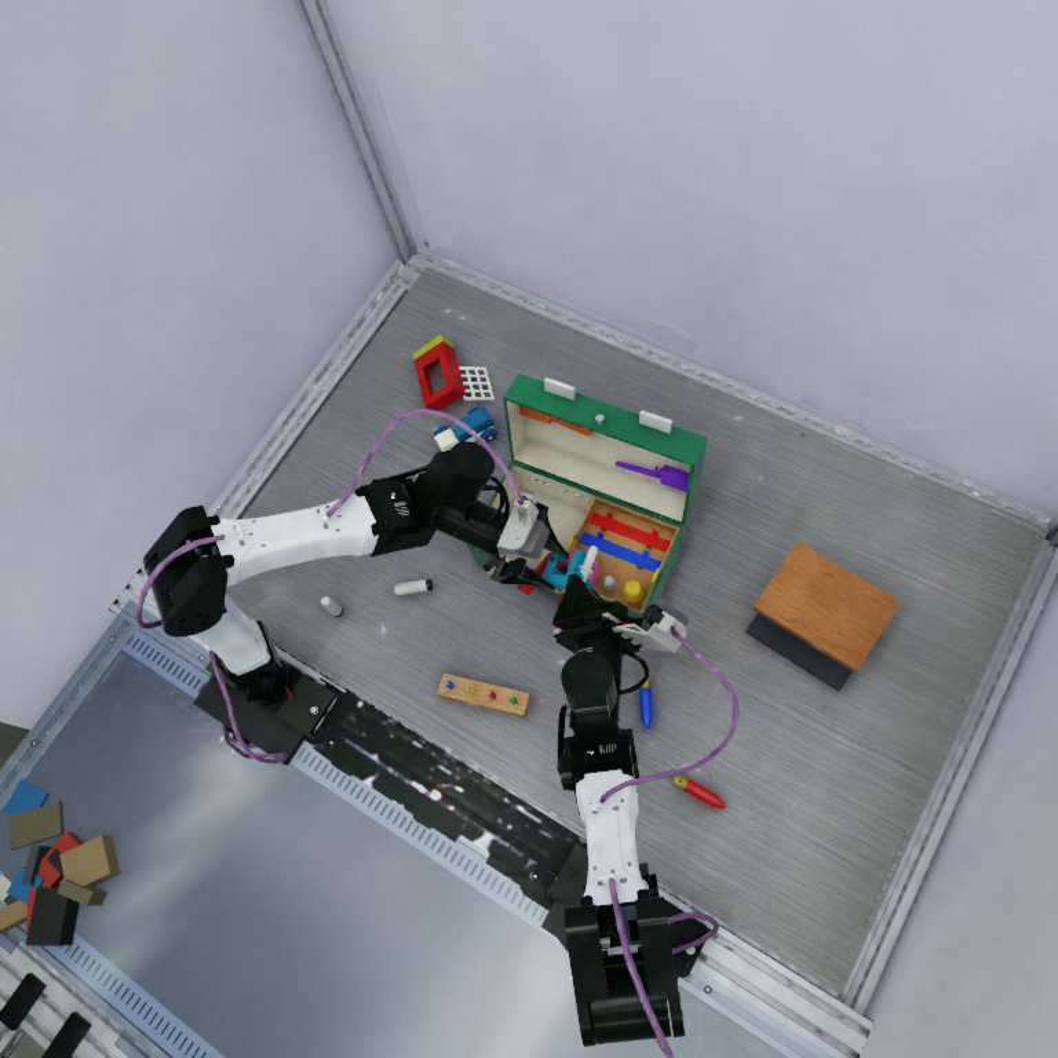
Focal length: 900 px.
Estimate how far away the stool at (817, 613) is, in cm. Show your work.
Actual size ≈ 15.1 cm
Endpoints: (769, 582), (871, 648)
Size in pixels = sqrt((871 - 769)^2 + (648 - 582)^2) = 121 px
Depth = focal length * actual size / size in pixels = 900 * 15.1 / 121 = 112.3 cm
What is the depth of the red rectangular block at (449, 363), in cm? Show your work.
Actual size ≈ 11.2 cm
Endpoints: (444, 337), (458, 399)
Size in pixels = sqrt((458 - 444)^2 + (399 - 337)^2) = 64 px
Depth = focal length * actual size / size in pixels = 900 * 11.2 / 64 = 157.5 cm
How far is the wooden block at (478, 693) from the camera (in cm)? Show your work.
Actual size ≈ 13.6 cm
Endpoints: (439, 684), (528, 706)
Size in pixels = sqrt((528 - 439)^2 + (706 - 684)^2) = 92 px
Depth = focal length * actual size / size in pixels = 900 * 13.6 / 92 = 133.0 cm
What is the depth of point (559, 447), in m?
1.35
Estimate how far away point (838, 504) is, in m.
1.36
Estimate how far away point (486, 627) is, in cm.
135.9
